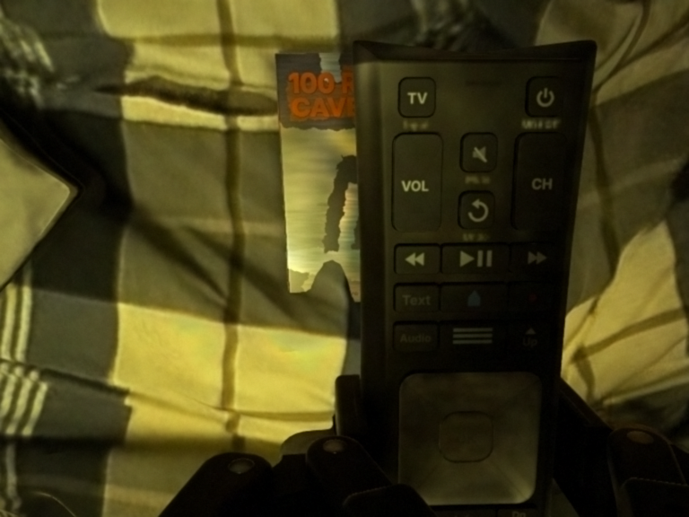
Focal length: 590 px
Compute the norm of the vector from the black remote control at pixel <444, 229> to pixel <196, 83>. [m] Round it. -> 0.32 meters
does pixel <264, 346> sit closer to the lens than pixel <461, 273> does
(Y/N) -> N
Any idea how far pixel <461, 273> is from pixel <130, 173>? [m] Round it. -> 0.35 meters
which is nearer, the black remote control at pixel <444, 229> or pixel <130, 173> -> the black remote control at pixel <444, 229>
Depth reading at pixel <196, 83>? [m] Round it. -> 0.41 meters
